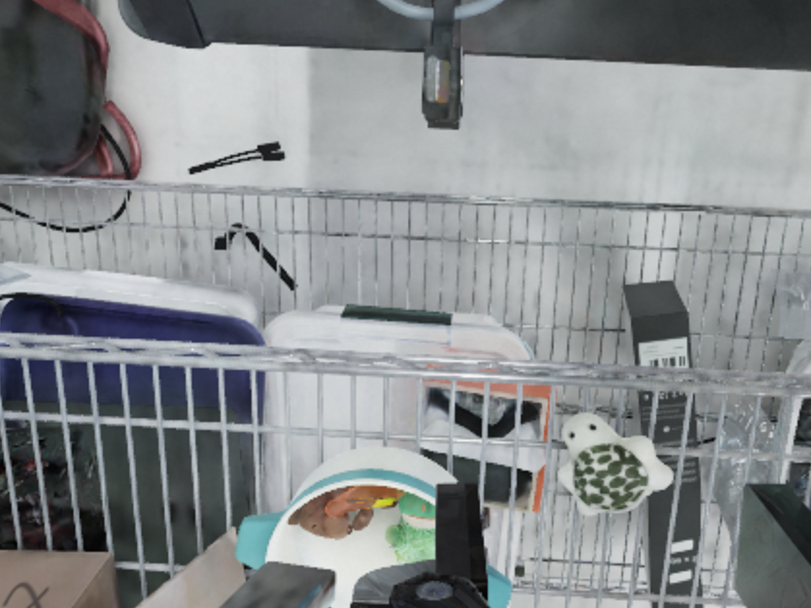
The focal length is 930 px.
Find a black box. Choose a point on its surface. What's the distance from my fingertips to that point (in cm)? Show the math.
Where the fingertips would meet: pixel (605, 529), depth ≈ 17.0 cm
Black box: pixel (662, 306), depth ≈ 103.5 cm
Forward = object depth - fingertip depth = 103.5 - 17.0 = 86.5 cm
Right of the fingertips ≈ 20.5 cm
Down from the fingertips ≈ -12.6 cm
Total distance = √(forward² + right² + down²) = √(86.5² + 20.5² + (-12.6)²) = 89.8 cm
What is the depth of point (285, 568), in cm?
12.1
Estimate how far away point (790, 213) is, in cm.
108.4
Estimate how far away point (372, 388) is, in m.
1.008
